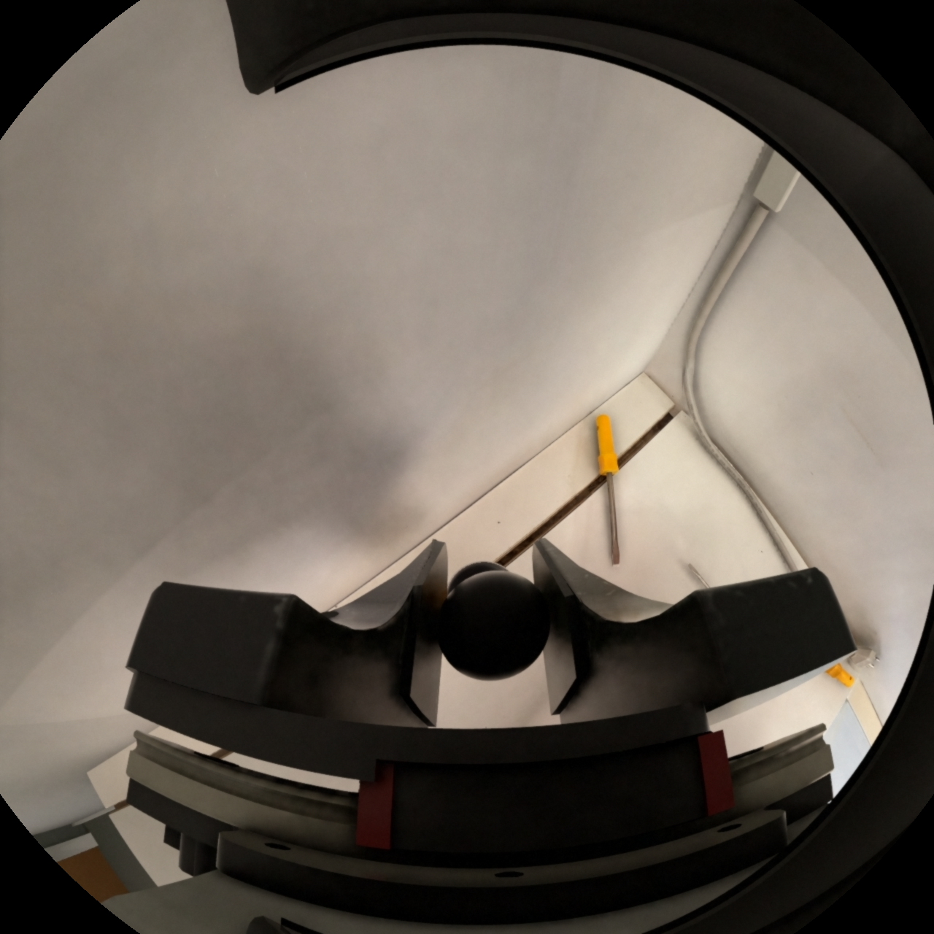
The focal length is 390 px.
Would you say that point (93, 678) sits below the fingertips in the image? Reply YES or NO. YES
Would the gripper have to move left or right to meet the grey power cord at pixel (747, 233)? right
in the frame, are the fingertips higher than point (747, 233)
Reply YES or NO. NO
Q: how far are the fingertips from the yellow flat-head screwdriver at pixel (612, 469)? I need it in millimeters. 219
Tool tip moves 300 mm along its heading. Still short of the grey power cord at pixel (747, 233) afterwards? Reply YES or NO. NO
